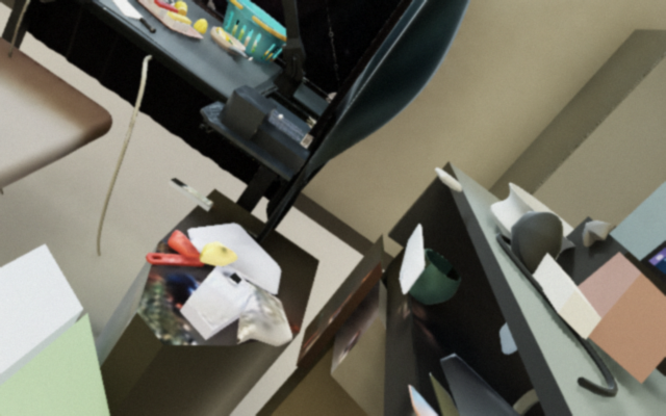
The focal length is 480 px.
foreground pick, the point at (x=535, y=23) vs the yellow toy at (x=209, y=251): The yellow toy at (x=209, y=251)
viewer distance to the point at (x=334, y=215): 9.4 feet
the red toy utensil at (x=184, y=260) vs the point at (x=318, y=177) farther: The point at (x=318, y=177)
depth reading for the point at (x=114, y=76): 6.4 feet
depth to the point at (x=588, y=128): 7.1 feet
the point at (x=311, y=202) camera depth: 9.3 feet
distance camera to the point at (x=256, y=22): 5.2 feet
the red toy utensil at (x=184, y=260) distance from the yellow toy at (x=209, y=251): 0.2 feet
